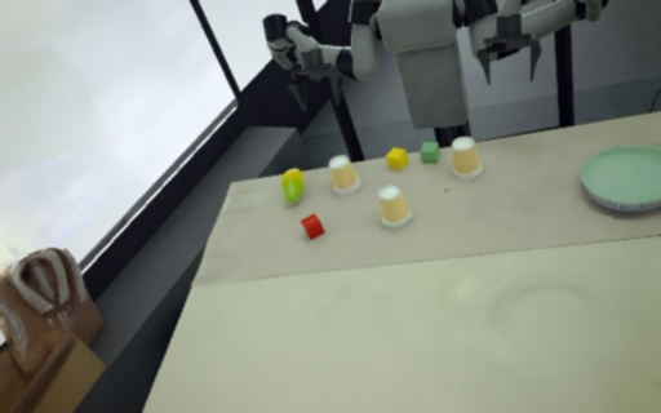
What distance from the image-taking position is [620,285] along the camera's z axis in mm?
1037

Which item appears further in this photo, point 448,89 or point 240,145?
point 240,145

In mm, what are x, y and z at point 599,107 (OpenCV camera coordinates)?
(1247, -458, 2654)

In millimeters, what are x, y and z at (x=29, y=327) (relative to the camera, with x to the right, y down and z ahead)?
(-952, 381, 1810)

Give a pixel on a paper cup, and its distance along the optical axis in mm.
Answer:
[462, 150], 1330 mm

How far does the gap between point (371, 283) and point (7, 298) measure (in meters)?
1.219

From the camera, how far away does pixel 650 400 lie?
2.872 feet

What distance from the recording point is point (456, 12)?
1466 mm

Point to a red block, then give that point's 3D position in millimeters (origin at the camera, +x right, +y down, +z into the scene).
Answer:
(309, 227), at (-50, 50, 1356)

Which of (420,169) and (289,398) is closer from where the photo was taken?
(289,398)

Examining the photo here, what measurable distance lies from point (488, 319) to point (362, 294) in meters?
0.267

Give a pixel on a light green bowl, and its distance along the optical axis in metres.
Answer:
[604, 177], 1.223 metres

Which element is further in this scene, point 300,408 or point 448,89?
point 448,89

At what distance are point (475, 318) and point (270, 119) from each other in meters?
2.125

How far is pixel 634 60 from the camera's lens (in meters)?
2.846

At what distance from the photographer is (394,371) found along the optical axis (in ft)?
3.432

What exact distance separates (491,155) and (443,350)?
0.565 meters

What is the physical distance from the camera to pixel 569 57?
221.7cm

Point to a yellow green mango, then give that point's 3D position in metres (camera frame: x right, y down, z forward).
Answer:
(291, 191), at (-0.102, -0.038, 1.477)

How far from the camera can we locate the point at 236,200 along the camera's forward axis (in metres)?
1.592

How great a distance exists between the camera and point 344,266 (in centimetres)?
128.1
